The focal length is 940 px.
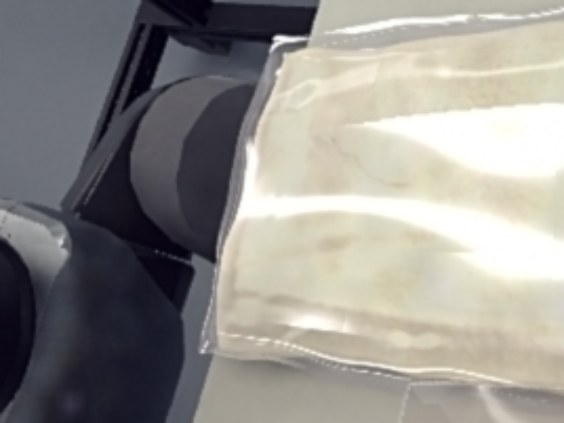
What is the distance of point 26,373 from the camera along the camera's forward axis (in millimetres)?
400

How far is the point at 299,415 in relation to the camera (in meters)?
0.263

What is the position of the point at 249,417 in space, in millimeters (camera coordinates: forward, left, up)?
(272, 9, -58)

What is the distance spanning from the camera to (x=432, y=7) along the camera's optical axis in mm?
276

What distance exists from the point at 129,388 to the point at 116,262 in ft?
0.193

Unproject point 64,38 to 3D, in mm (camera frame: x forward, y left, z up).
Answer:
(1602, 377, 299)

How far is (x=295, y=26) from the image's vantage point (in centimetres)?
115.6

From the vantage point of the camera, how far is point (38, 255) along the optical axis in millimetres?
414

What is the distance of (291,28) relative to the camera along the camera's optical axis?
115.9cm

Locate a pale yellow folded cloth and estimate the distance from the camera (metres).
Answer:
(537, 165), 0.232 metres

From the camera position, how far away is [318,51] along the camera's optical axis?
289 mm

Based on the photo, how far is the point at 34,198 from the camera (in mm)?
1524

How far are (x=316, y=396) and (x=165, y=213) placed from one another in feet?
0.684
